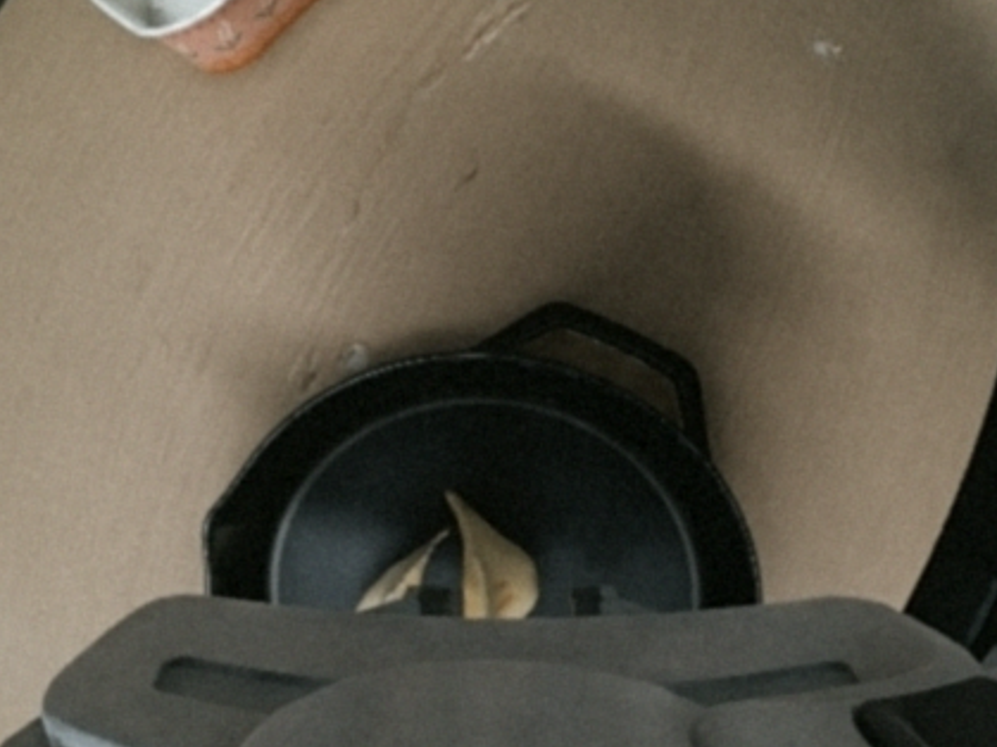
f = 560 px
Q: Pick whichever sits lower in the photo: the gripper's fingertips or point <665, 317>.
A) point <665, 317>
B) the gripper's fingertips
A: B)
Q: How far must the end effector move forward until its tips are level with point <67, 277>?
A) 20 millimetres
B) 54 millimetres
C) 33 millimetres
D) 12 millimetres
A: C)
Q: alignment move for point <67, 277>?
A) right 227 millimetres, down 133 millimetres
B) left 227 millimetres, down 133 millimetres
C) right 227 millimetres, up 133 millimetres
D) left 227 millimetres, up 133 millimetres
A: D)
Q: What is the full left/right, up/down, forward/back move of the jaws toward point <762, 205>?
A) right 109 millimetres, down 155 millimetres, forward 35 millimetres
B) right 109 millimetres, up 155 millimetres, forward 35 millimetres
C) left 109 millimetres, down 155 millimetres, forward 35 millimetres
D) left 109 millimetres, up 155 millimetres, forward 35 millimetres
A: B)
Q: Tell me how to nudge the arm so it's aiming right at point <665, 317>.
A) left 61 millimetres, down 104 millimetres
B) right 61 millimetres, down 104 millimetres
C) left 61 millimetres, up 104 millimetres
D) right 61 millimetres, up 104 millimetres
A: D)
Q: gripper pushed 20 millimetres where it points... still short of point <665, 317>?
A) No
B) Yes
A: B)
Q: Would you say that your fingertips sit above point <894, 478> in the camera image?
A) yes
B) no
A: B)
